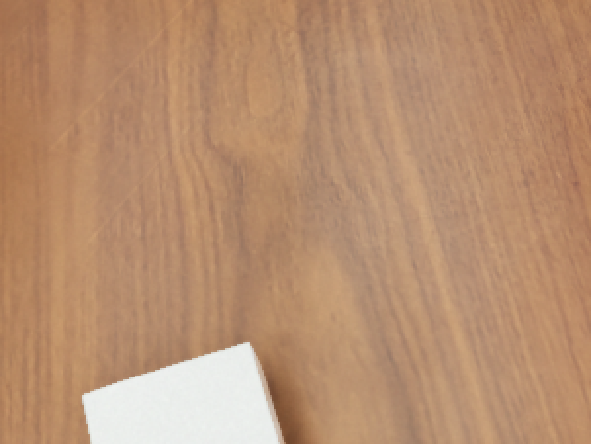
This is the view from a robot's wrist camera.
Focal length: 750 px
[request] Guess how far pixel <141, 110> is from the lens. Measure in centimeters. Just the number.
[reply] 34
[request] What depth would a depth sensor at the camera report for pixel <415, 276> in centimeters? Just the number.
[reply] 29
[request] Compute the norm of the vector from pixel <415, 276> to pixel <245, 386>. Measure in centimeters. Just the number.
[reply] 9
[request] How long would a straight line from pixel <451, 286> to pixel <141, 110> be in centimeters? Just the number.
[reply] 16
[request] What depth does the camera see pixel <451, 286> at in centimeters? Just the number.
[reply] 29
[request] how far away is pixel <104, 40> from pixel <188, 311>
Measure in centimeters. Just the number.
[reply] 14
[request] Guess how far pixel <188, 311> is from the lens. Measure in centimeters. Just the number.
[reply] 29
